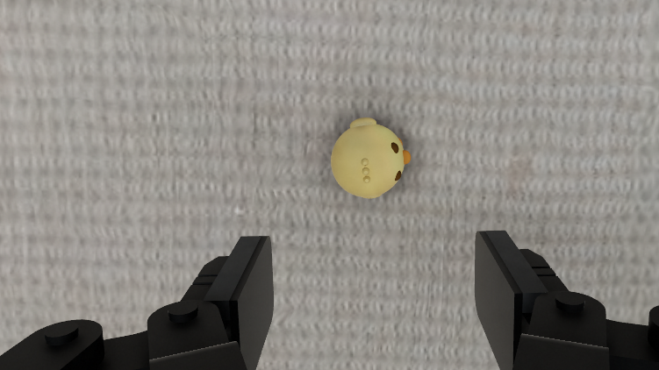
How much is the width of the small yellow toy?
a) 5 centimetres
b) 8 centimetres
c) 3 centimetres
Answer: c
